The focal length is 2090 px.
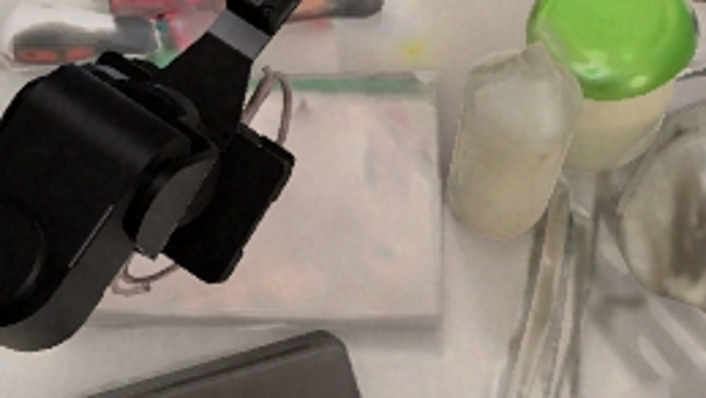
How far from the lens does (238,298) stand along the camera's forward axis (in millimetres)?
1084

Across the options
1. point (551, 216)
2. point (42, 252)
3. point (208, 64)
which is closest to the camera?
point (42, 252)

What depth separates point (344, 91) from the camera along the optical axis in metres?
1.145

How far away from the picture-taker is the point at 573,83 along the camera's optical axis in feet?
3.416

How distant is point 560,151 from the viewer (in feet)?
3.468

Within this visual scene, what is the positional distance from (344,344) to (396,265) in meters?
0.060

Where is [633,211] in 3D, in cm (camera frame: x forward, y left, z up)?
(111.4, -15.0, -0.7)

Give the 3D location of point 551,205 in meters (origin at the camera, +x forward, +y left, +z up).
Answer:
(1.124, -0.107, -0.004)

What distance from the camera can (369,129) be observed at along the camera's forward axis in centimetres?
113.5

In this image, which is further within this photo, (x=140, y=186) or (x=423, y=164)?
(x=423, y=164)

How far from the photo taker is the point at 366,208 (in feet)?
3.652

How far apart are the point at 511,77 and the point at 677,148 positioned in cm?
14.8

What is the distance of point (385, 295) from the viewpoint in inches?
42.91

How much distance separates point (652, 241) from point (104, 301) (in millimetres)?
290

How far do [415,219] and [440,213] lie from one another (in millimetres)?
14

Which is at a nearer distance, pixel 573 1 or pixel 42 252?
pixel 42 252

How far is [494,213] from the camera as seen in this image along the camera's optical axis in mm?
1101

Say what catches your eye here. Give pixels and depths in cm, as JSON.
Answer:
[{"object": "white squeeze bottle", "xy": [492, 164], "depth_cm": 106.6}]
